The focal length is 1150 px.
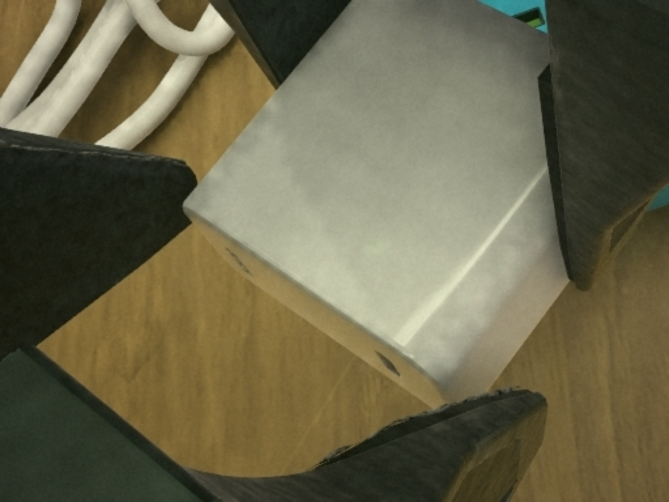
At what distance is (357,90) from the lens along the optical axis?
18.0cm

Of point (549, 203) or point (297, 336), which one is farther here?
point (297, 336)

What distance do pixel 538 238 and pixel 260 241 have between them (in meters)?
0.04

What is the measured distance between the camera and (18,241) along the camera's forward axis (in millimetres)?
177

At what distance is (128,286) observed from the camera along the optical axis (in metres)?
0.33

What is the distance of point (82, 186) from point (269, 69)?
35mm

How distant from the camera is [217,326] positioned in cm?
31.6

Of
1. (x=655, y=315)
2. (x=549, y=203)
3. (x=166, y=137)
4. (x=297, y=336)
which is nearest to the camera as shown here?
(x=549, y=203)

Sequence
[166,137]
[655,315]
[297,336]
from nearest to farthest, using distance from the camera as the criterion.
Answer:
[655,315]
[297,336]
[166,137]

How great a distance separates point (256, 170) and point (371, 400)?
0.13m

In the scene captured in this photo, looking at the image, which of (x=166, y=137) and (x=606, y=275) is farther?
(x=166, y=137)

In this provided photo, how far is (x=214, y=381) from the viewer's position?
30.9cm

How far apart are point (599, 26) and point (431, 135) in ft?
0.22

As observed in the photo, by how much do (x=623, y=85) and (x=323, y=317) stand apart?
0.08 meters

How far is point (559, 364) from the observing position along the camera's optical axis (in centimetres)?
28.5

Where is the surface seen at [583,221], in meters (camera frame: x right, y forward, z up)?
(0.033, 0.152, 0.004)

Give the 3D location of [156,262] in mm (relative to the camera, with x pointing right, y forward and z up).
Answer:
(-51, 330, -3)

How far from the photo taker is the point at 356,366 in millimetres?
299

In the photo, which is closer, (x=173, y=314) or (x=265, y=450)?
(x=265, y=450)

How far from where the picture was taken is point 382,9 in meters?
0.18

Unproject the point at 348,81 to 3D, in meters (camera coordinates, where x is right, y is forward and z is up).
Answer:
(0.002, 0.181, 0.026)

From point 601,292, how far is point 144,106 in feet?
0.47

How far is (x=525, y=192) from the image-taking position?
16.4 centimetres
